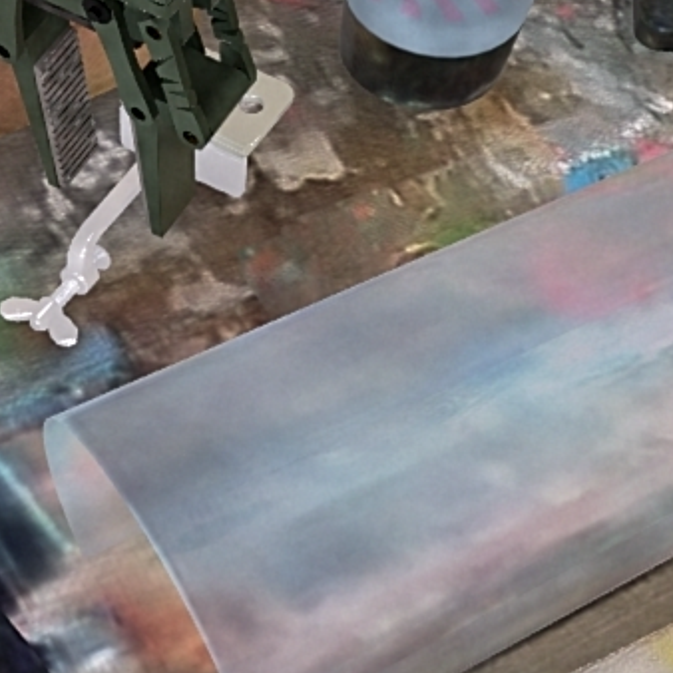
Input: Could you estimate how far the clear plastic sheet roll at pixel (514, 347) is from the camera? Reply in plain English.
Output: From the lens, the clear plastic sheet roll at pixel (514, 347) is about 56.6 centimeters away.
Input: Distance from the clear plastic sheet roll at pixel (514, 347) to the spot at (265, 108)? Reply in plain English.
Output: The straight-line distance between the spot at (265, 108) and the clear plastic sheet roll at pixel (514, 347) is 18.9 centimeters.
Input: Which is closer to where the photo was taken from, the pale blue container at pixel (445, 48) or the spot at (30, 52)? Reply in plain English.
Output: Of the pale blue container at pixel (445, 48) and the spot at (30, 52), the lower depth value goes to the spot at (30, 52).
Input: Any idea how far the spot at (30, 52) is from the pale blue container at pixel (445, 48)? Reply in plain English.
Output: The spot at (30, 52) and the pale blue container at pixel (445, 48) sit about 18.2 centimeters from each other.
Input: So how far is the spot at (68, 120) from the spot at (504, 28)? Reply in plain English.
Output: A straight line from the spot at (68, 120) to the spot at (504, 28) would be 18.3 centimeters long.
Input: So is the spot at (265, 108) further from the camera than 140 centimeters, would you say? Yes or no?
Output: no
